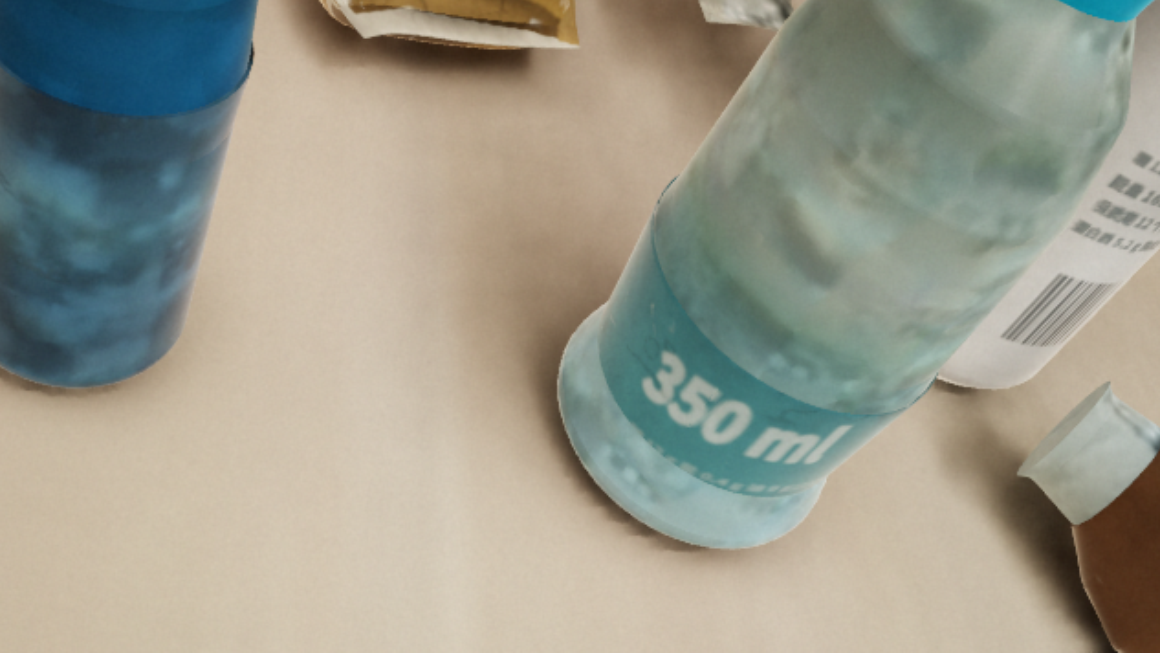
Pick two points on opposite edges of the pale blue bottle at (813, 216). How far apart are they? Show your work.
Physical size ≈ 6.1 cm
Endpoints: (705, 138), (973, 331)
Size in the image = √((973 − 705)² + (331 − 138)²) = 330 px
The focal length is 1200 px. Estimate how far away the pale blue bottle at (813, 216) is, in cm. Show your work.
Depth = focal length × physical size / size in the image = 1200 × 6.1 / 330 = 22.2 cm
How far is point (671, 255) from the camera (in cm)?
23.3
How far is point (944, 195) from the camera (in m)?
0.194
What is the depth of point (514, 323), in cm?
29.0
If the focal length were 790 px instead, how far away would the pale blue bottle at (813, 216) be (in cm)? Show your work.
Depth = focal length × physical size / size in the image = 790 × 6.1 / 330 = 14.6 cm
